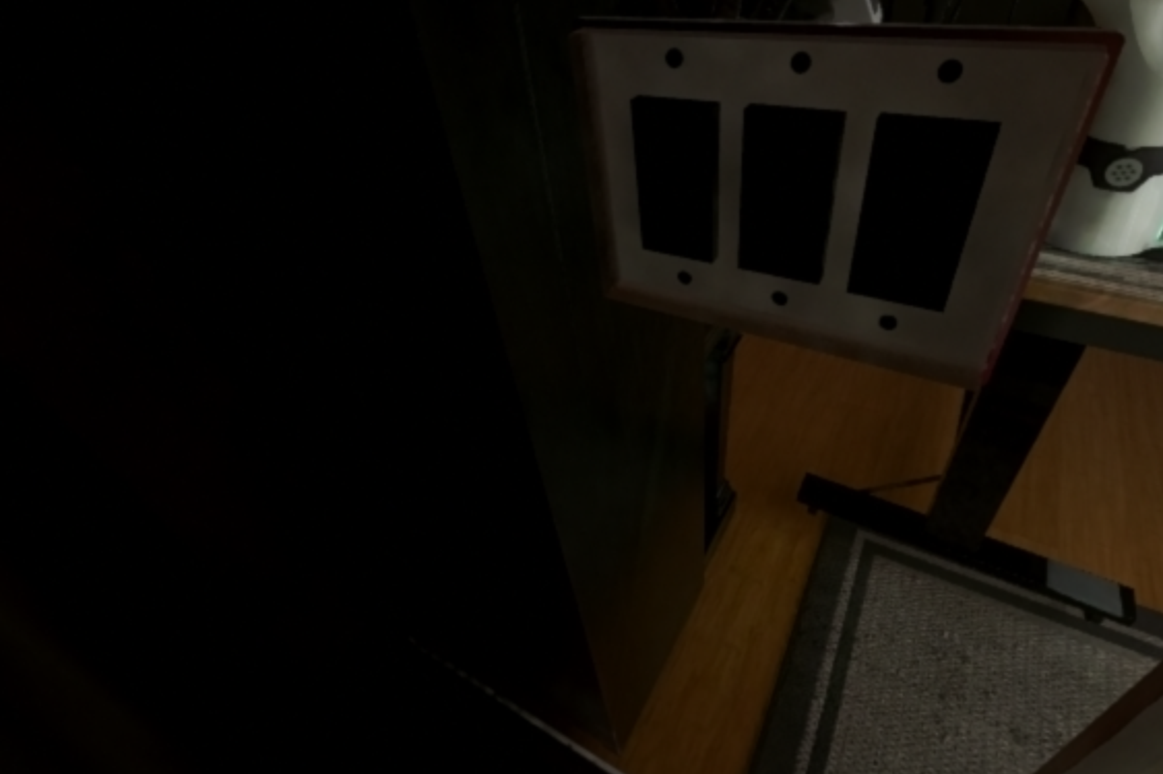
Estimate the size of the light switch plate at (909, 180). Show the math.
Actual span ≈ 17.7 cm
Edge pixels: (591, 199), (1057, 210)
Span in pixels = sqrt((1057 - 591)^2 + (210 - 199)^2) = 466 px
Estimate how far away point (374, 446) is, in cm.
73.2
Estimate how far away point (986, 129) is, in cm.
17.6
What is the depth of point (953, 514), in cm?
114.2
